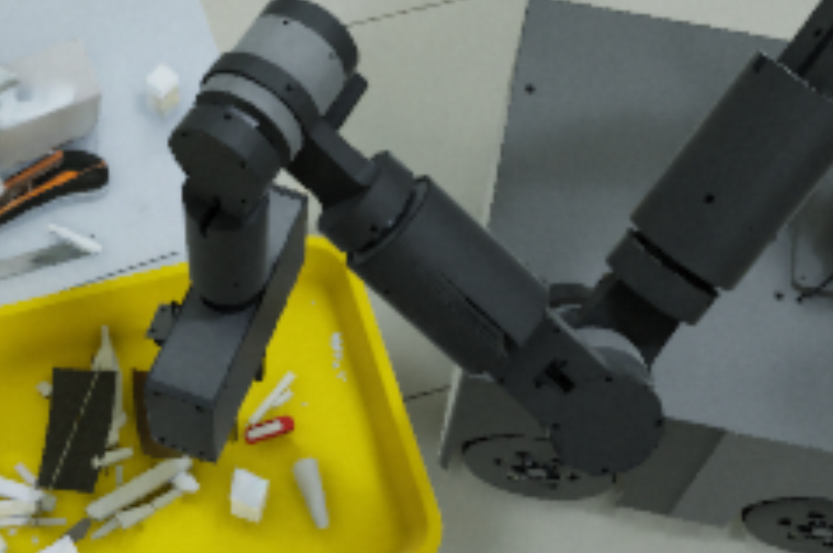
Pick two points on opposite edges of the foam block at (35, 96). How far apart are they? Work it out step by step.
Real size ≈ 7.9 cm
Edges: (21, 58), (55, 150)
Apparent size = √((55 - 21)² + (150 - 58)²) = 98 px
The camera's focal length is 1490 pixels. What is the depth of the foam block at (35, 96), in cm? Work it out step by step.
Depth = focal length × real size / apparent size = 1490 × 7.9 / 98 = 120.1 cm
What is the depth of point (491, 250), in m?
0.794
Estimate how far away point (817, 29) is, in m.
0.834
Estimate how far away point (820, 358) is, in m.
1.625
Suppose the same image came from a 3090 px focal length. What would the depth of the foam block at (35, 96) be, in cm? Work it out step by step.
Depth = focal length × real size / apparent size = 3090 × 7.9 / 98 = 249.1 cm
